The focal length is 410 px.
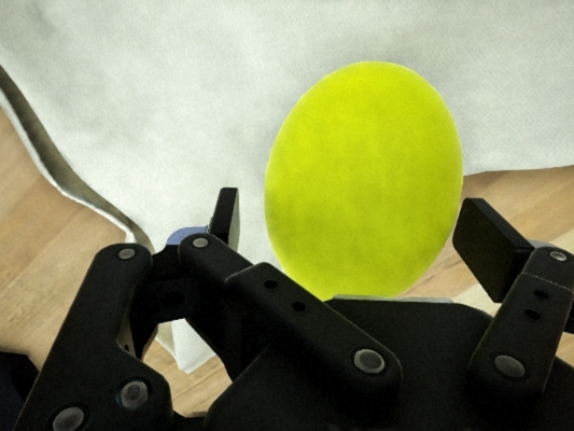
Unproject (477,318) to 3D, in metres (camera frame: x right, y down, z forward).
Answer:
(0.044, 0.024, 0.094)

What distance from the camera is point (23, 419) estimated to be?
63mm

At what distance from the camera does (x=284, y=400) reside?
0.072 m

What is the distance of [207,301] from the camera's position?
114mm

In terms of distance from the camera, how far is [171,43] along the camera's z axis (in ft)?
0.548

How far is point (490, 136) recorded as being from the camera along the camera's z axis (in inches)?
6.72

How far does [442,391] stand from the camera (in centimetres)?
7.6

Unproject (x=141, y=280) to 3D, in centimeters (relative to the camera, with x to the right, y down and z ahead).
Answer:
(-3.6, 1.6, 10.0)

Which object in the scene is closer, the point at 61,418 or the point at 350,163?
the point at 61,418

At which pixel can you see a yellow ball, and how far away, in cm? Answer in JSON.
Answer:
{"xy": [366, 183], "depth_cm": 11.6}

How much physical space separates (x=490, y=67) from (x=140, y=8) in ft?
0.468

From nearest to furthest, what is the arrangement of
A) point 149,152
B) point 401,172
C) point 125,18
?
point 401,172
point 125,18
point 149,152

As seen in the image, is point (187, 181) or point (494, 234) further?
point (187, 181)

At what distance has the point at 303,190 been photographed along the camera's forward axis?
12.6 cm

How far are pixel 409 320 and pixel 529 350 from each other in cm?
2.3

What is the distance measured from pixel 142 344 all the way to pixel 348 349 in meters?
0.060

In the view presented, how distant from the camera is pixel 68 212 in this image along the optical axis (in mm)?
213

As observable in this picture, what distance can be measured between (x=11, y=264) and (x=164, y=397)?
0.211 m
